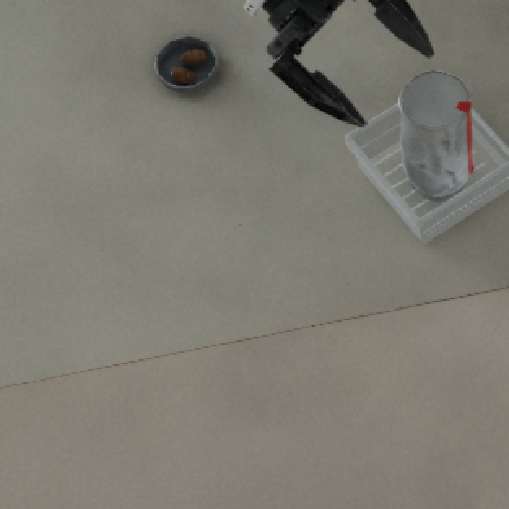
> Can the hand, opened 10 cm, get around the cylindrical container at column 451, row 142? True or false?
True
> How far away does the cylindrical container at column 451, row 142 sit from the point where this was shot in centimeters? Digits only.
106.4
